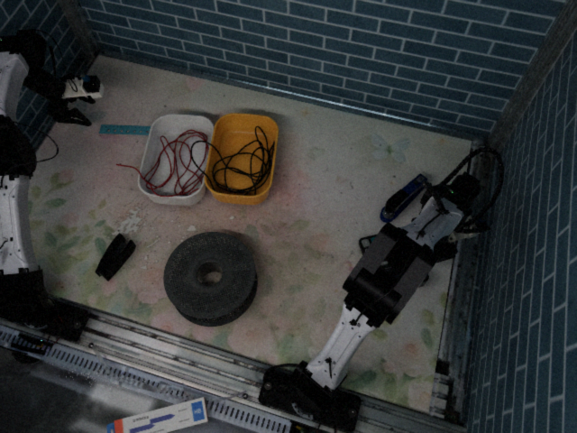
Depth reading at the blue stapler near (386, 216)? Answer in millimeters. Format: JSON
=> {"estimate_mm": 1188}
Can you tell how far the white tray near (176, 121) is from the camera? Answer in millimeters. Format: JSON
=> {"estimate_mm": 1285}
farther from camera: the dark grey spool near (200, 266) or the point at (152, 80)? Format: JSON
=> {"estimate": "point at (152, 80)"}
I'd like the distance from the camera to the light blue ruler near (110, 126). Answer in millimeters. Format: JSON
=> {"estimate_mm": 1334}
